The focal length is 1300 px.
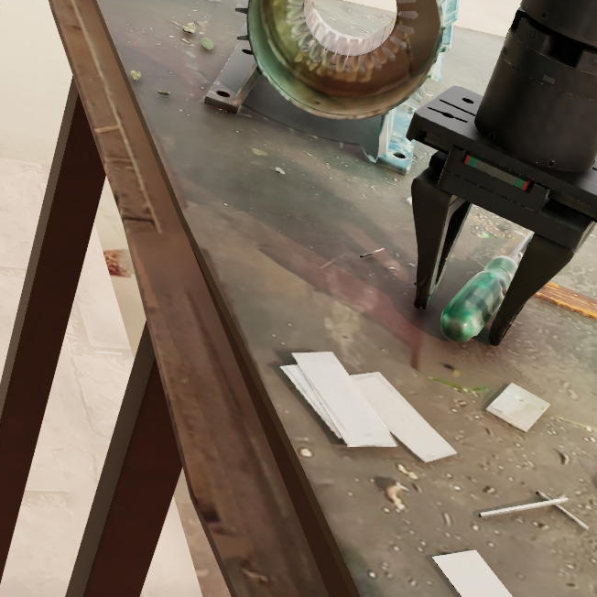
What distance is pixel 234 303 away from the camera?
589 mm

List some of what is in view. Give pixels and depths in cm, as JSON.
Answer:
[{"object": "off-white square tile", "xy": [528, 406], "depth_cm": 58.6}, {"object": "finned motor housing", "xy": [418, 16], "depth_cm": 77.1}, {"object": "loose paper strip", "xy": [341, 413], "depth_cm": 53.1}]

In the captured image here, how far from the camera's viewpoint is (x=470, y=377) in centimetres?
59.7

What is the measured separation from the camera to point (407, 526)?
488 millimetres

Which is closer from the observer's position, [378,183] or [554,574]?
[554,574]

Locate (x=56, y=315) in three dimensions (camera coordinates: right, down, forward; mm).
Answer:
(-198, 14, 1067)

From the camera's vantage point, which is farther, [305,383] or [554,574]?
[305,383]

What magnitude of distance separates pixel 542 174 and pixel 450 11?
22.6 centimetres

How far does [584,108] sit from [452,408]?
0.462 ft

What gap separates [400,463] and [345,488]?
0.035 metres

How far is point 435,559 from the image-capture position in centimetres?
47.2

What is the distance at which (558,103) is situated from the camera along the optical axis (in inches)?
21.67

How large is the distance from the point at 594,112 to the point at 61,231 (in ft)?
1.852

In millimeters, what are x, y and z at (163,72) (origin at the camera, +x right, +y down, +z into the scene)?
(-83, -139, 802)

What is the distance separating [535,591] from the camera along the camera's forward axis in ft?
1.566

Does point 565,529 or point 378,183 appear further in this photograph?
point 378,183

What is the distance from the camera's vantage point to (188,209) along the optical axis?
2.149 feet

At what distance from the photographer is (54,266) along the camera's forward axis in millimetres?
1041
